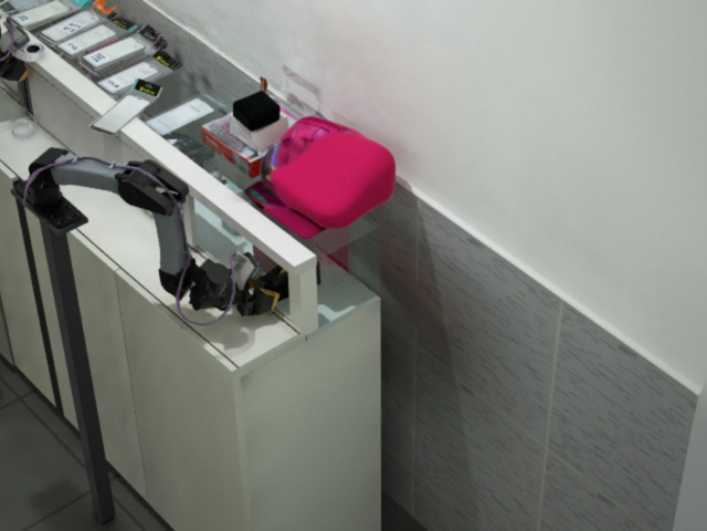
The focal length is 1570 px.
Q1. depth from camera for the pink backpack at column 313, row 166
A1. 11.7 ft

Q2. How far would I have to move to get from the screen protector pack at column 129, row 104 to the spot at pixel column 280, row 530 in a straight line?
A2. 3.7 ft

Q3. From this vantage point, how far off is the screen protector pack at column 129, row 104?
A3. 12.9 ft

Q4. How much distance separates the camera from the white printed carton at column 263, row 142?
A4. 12.1 ft

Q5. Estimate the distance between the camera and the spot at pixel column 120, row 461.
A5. 14.3 ft

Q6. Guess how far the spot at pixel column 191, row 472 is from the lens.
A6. 13.0 ft

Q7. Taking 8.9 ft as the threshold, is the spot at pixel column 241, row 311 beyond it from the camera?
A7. yes

